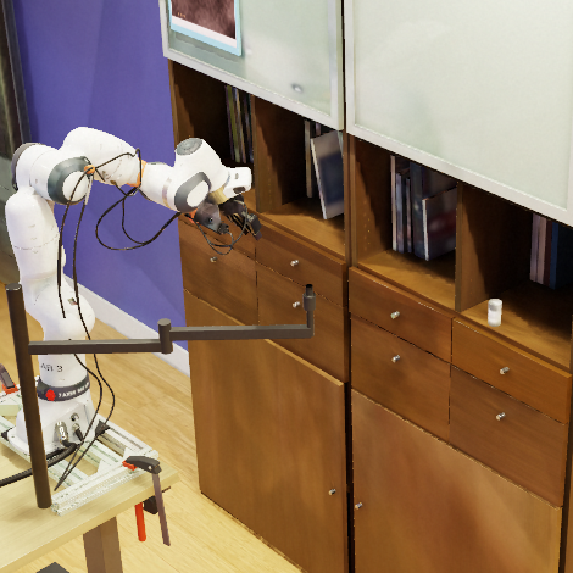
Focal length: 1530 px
What's the depth to point (341, 485)? Tell me briefly.
Answer:
Along the camera's viewing axis, point (341, 485) is 13.4ft out.
Camera-to-drawer @ (490, 427) range? Tell me briefly.
Answer:
The camera sees the drawer @ (490, 427) at a depth of 11.6ft.
Report the depth value at point (285, 29). Tell me briefly.
Answer:
From the lens, point (285, 29) is about 11.9ft away.
Figure out whether point (465, 322) or point (278, 432) is nearer the camera. Use a full sentence.
Answer:
Out of point (278, 432) and point (465, 322), closest to the camera is point (465, 322).
distance camera point (205, 161)
Tell me briefly.
Answer:
Point (205, 161) is at a depth of 12.2ft.
